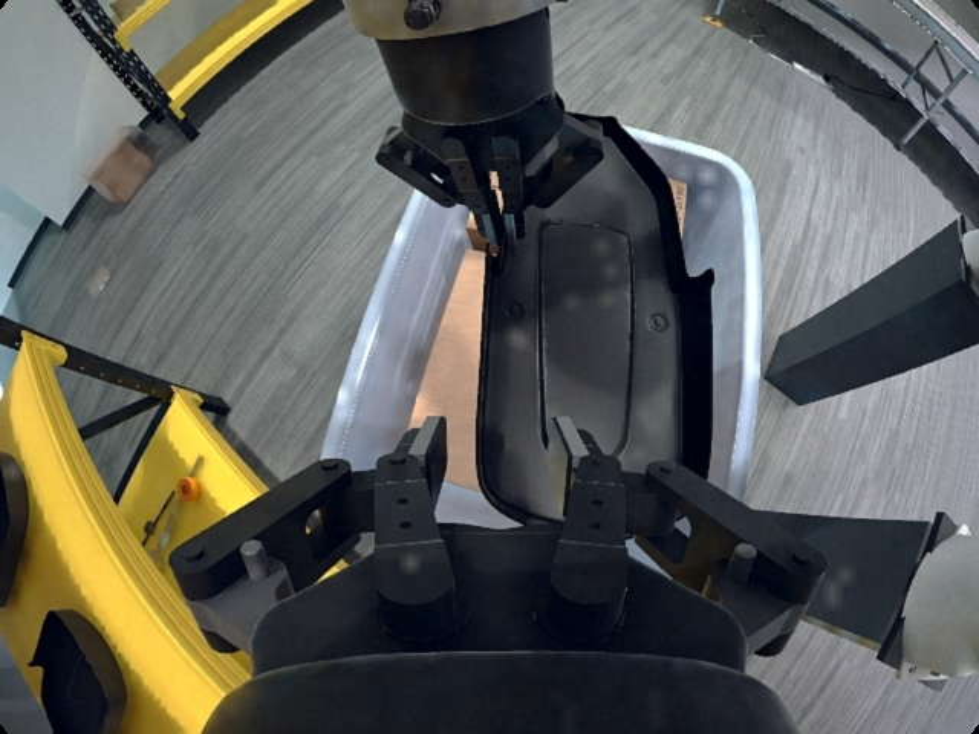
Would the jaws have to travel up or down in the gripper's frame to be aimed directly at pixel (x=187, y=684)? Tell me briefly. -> Shift down.
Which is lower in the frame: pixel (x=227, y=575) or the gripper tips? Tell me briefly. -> Pixel (x=227, y=575) is lower in the frame.
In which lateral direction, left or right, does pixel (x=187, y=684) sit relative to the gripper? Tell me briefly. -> Confirmed: left.
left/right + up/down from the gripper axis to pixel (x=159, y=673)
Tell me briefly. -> Roughly 338 mm left and 295 mm down.
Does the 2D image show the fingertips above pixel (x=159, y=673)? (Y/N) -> Y.
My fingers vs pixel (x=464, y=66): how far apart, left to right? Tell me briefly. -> About 13 mm left.
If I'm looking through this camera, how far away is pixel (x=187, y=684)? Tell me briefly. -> Roughly 244 mm.
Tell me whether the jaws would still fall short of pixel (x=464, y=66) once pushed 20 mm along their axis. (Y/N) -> N.
